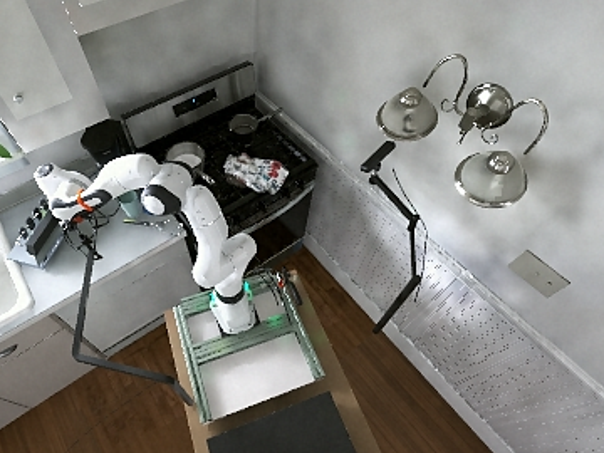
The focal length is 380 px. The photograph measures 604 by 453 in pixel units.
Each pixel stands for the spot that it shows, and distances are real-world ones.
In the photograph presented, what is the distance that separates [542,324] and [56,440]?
2.41m

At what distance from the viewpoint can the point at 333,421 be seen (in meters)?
1.36

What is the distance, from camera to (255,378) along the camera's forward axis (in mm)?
1475

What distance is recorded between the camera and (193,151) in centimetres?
186.4

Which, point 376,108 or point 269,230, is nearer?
point 376,108

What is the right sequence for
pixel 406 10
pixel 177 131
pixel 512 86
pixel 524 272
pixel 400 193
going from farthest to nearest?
pixel 177 131 > pixel 400 193 > pixel 524 272 > pixel 406 10 > pixel 512 86

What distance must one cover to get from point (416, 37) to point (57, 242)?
5.373ft

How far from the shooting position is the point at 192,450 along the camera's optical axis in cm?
196.6

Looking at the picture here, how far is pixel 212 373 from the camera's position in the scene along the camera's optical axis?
1466 millimetres

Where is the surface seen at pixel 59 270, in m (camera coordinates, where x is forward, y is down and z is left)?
(1.511, 0.192, 1.050)

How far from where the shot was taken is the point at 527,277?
1446 mm

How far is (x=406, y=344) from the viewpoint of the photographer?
231.9 centimetres

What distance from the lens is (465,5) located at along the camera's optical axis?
1158 millimetres

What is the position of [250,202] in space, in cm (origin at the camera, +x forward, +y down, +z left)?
(182.4, -11.9, 25.9)

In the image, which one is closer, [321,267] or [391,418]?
[391,418]

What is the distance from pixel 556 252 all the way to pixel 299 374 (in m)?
0.99

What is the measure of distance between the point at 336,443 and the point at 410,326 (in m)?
1.03
